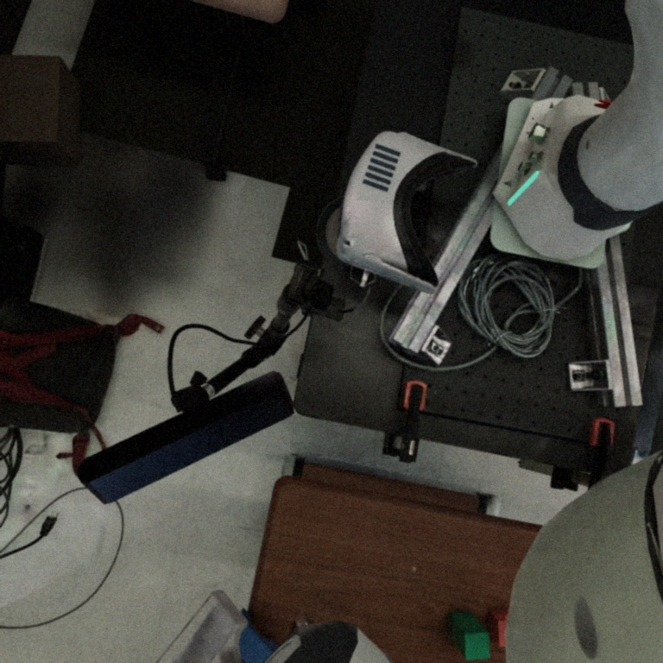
At what distance from the camera does the green rectangular block at 474,634 appear?
[a] 33.3 cm
[b] 56.8 cm
=> [b] 56.8 cm
Give me the range from the camera to the grey rucksack at 59,369.
[a] 118.5 cm
[b] 167.4 cm
=> [a] 118.5 cm
Which is the far one, the headset at 362,236 or the coiled grey cable at 527,286?
[a] the headset
[b] the coiled grey cable
=> [b] the coiled grey cable
Which has the larger distance to the camera, the point at 539,367 or the point at 578,581?
[a] the point at 578,581
[b] the point at 539,367
=> [b] the point at 539,367
What's the camera depth reading for the point at 441,97?
[a] 205.8 cm
[b] 147.0 cm
[c] 75.0 cm
[d] 105.0 cm
=> [c] 75.0 cm
What's the z-distance of the point at 615,611 from the camera?
[a] 37.7 cm
[b] 20.1 cm
[c] 10.7 cm
=> [c] 10.7 cm
